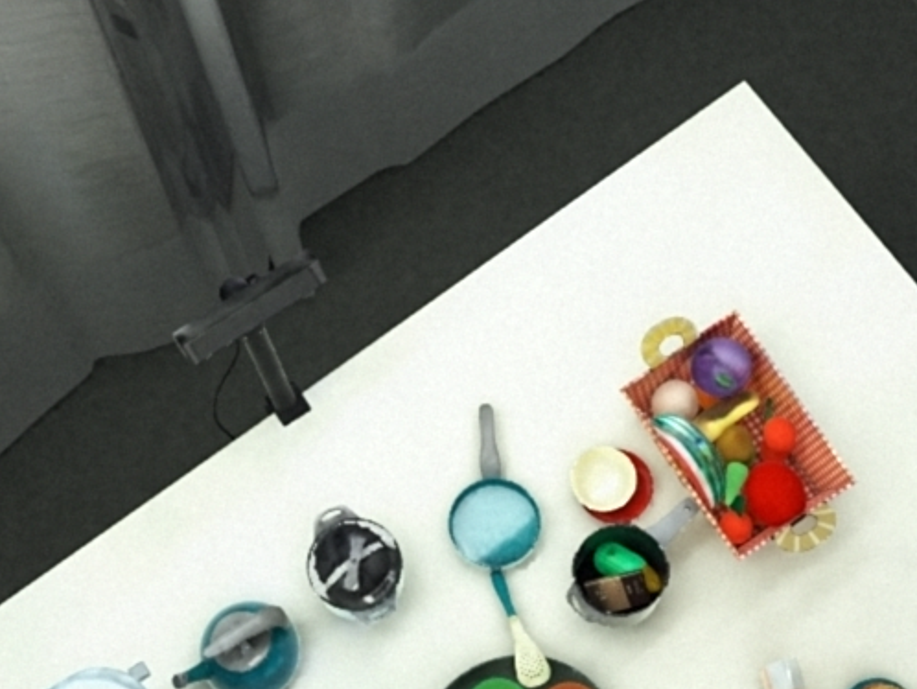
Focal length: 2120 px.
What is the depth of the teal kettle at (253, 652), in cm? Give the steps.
Real size ~ 11.9 cm
Edge pixels: (199, 641), (298, 662)
Apparent size = sqrt((298 - 199)**2 + (662 - 641)**2) = 101 px
Distance from the camera = focal length * real size / apparent size = 2120 * 11.9 / 101 = 249.8 cm
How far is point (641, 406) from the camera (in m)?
2.677
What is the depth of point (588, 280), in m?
2.744
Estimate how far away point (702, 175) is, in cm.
279.7
